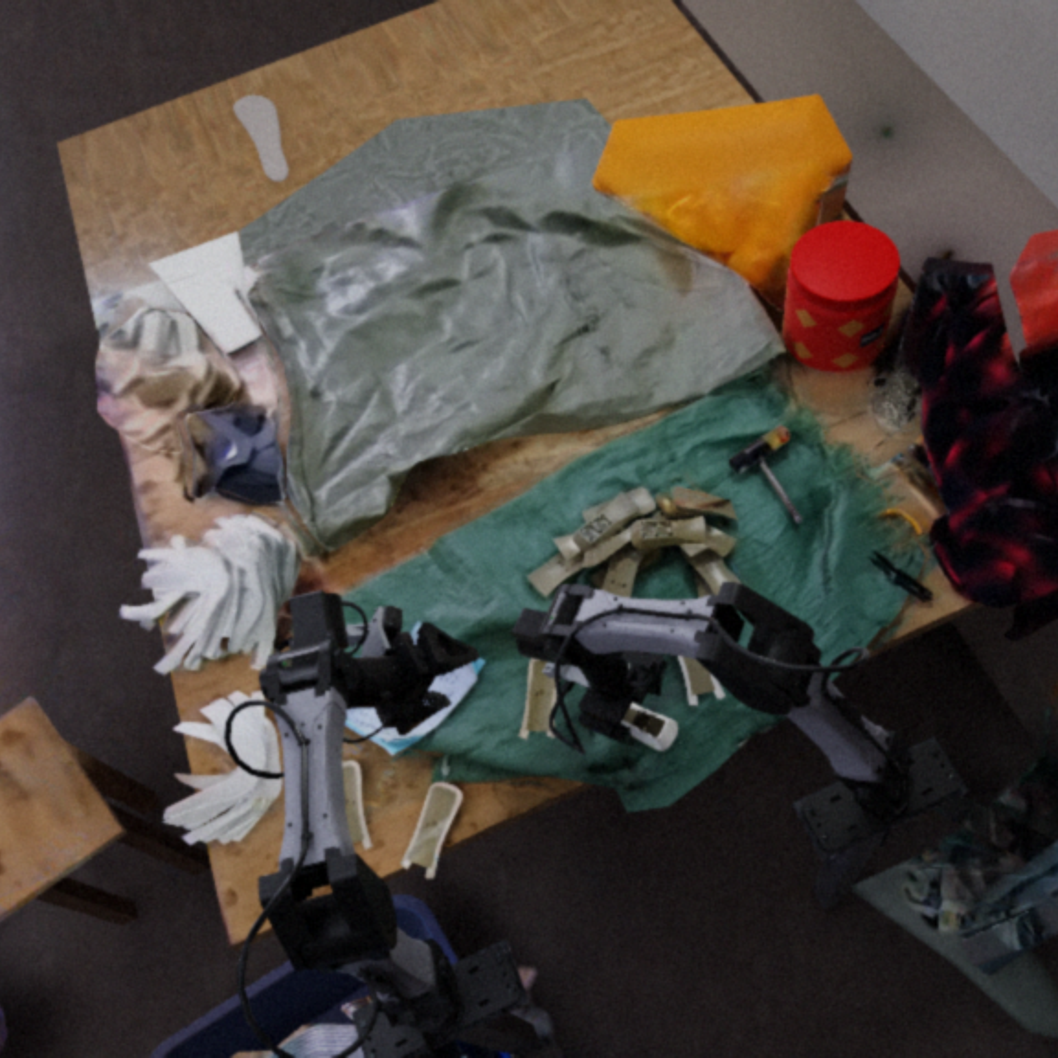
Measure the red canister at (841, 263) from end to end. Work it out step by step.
Physical size ≈ 16.3 cm
Edges: (789, 263), (899, 263)
Apparent size = 899 − 789 = 110 px
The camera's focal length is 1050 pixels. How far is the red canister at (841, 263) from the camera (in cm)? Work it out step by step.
Depth = focal length × physical size ÷ apparent size = 1050 × 16.3 ÷ 110 = 155.6 cm
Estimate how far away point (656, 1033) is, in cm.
190.7
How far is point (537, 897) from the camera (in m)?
2.05
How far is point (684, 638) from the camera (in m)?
1.08
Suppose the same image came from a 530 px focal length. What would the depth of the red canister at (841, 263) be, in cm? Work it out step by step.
Depth = focal length × physical size ÷ apparent size = 530 × 16.3 ÷ 110 = 78.5 cm
